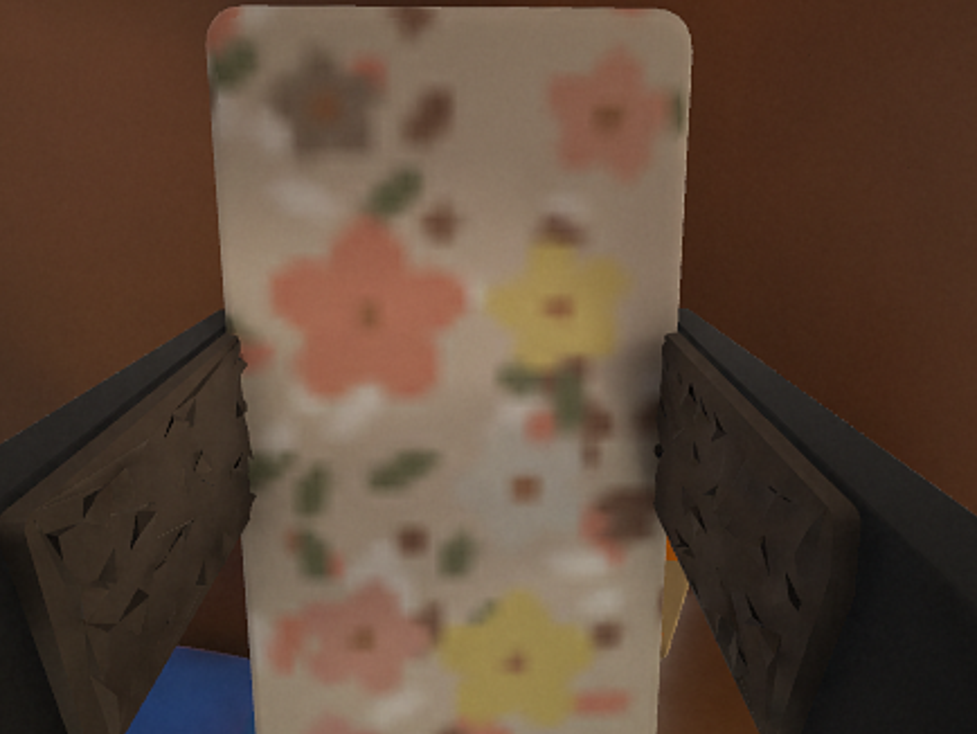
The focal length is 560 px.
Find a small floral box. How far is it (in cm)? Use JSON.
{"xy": [388, 647], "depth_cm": 7.9}
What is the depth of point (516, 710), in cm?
8.1
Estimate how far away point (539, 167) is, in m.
0.069
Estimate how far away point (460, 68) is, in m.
0.067
